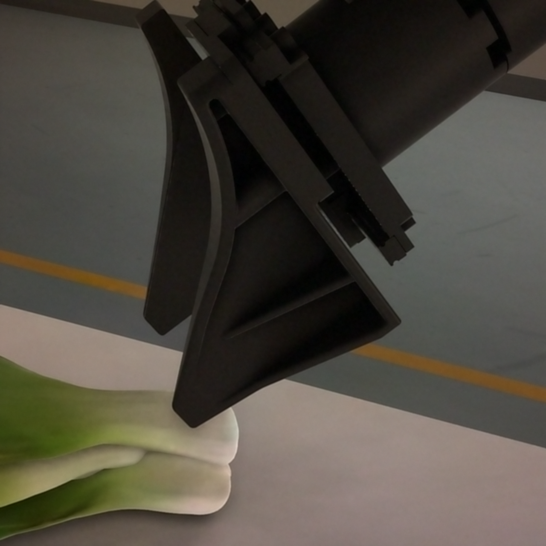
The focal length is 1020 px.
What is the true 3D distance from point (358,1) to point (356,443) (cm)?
20.1
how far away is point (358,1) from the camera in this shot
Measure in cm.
31.7
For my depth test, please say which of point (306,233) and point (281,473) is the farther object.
point (281,473)
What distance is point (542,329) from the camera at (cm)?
225.7
